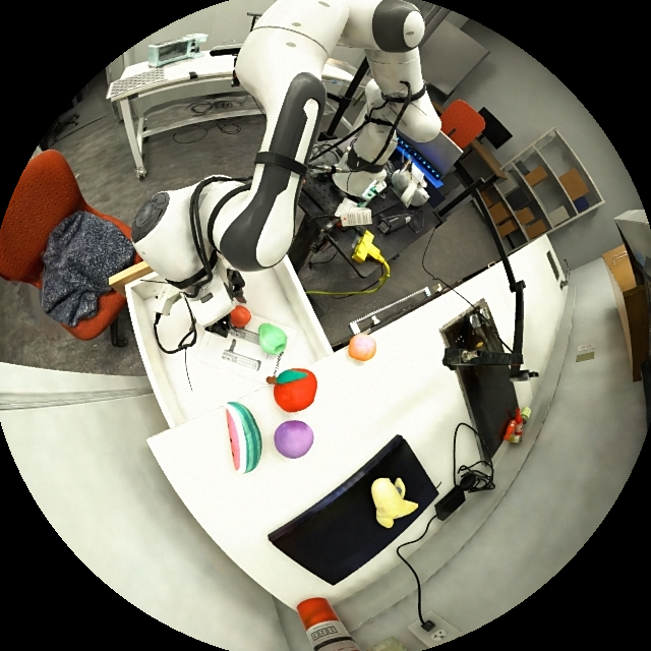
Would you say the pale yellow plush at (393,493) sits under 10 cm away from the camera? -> No.
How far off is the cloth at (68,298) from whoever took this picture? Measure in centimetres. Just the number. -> 50.9
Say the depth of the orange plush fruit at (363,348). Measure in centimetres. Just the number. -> 42.6
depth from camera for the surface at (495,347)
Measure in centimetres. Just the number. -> 64.1
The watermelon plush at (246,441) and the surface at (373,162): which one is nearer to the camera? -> watermelon plush at (246,441)
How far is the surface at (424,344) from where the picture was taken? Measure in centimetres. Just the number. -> 53.2
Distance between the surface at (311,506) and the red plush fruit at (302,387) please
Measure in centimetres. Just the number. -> 25.9
